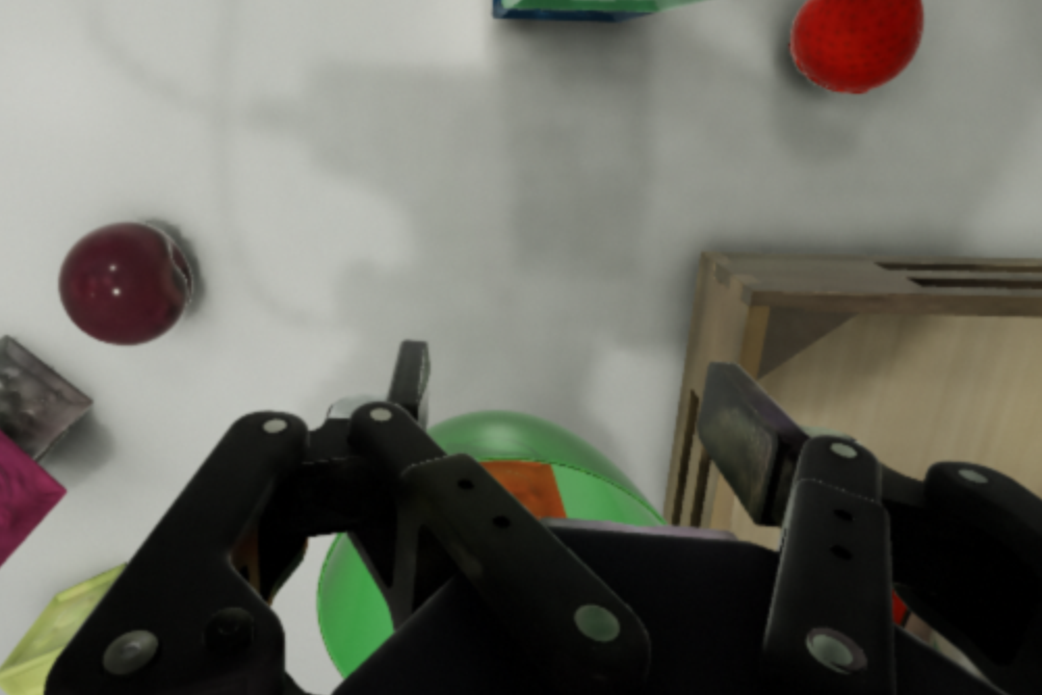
[request] Find which of the dark red fruit and the red toy lies farther from the camera.
[reply] dark red fruit
[request] the dark red fruit how wide
(Unit: meters)
[reply] 0.053
